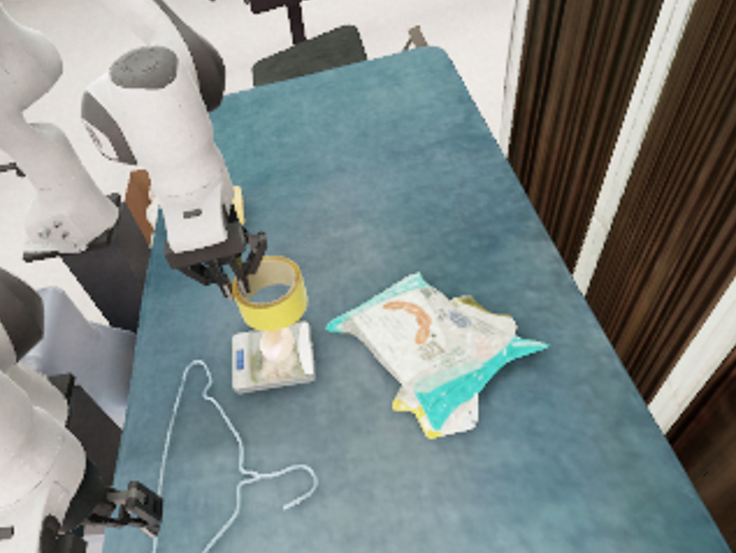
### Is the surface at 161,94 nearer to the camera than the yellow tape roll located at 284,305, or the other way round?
The surface at 161,94.

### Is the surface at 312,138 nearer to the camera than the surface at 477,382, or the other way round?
The surface at 477,382.

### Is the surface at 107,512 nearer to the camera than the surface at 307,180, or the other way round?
The surface at 107,512.

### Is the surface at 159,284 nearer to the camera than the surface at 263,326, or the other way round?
The surface at 263,326.

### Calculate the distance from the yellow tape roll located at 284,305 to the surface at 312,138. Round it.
About 0.61 m.

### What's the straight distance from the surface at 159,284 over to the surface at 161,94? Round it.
About 0.54 m.

